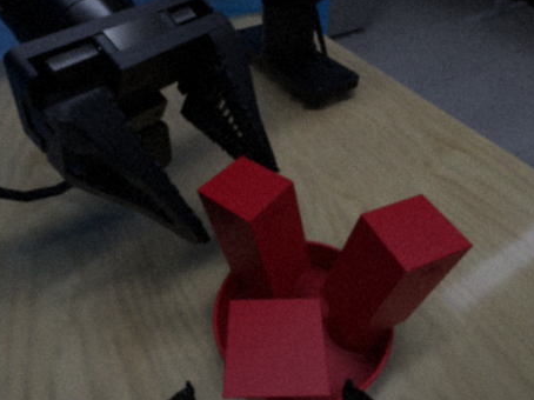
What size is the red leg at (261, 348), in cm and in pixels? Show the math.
Actual size ~ 3.5 cm
Edge pixels: (226, 349), (325, 347)
Apparent size = sqrt((325 - 226)**2 + (349 - 347)**2) = 99 px
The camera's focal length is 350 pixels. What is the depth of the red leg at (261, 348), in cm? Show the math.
Distance from the camera = focal length * actual size / apparent size = 350 * 3.5 / 99 = 12.4 cm
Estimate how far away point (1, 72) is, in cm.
45.9
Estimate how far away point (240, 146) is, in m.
0.21
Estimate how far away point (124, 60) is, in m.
0.15
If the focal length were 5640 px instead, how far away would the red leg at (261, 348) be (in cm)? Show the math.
Distance from the camera = focal length * actual size / apparent size = 5640 * 3.5 / 99 = 199.4 cm
